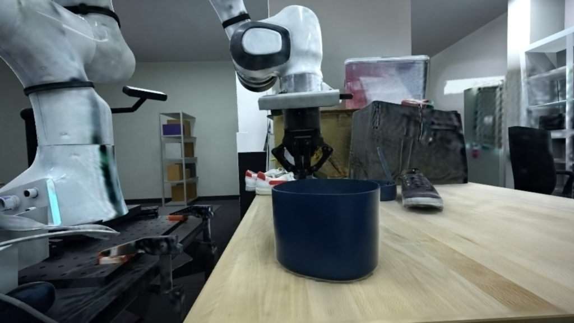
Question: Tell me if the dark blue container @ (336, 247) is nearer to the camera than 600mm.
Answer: Yep

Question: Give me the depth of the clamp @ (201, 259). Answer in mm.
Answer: 544mm

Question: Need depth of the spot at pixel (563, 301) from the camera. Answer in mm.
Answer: 206mm

